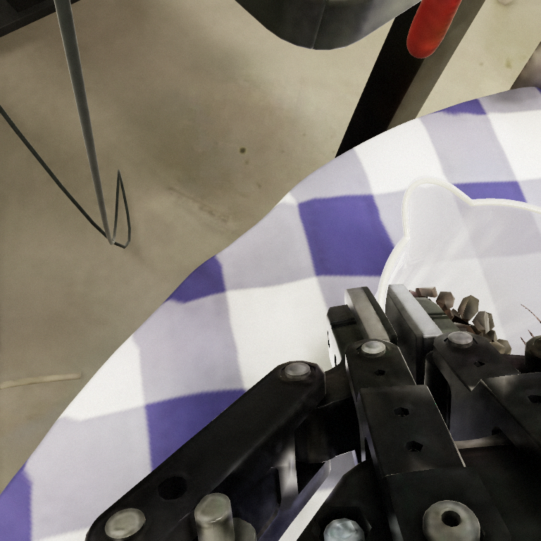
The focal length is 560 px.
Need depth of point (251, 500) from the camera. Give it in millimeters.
97 millimetres or so.

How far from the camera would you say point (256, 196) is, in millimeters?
Roughly 1145 millimetres.

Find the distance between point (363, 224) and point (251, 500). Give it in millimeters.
Straight line: 190 millimetres.

